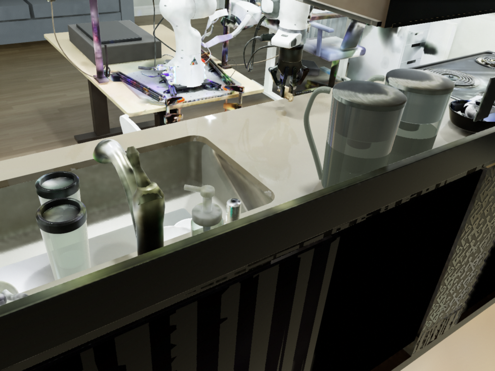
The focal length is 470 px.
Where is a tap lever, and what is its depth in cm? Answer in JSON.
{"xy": [141, 177], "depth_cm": 81.1}
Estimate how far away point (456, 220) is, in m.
1.465
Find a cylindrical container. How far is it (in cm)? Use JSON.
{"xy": [63, 232], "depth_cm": 94.1}
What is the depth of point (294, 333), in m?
1.186
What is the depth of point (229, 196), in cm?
134.0
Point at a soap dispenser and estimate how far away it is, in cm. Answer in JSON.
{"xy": [202, 211], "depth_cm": 86.3}
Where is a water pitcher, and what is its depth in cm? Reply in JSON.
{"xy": [358, 146], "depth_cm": 104.8}
